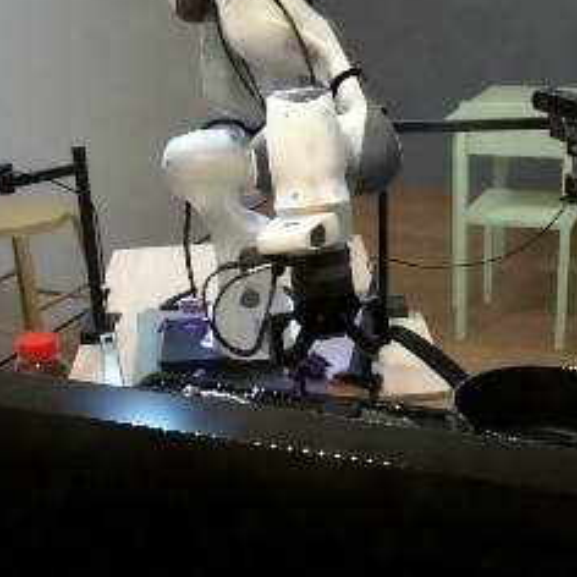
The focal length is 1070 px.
camera depth of the spot at (96, 331)	2.1 meters
depth order the spot at (563, 411) vs the spot at (18, 392) - farther	The spot at (563, 411)
the spot at (18, 392) distance from the spot at (563, 411)	0.7 meters
estimated depth of the spot at (245, 116)	1.7 meters
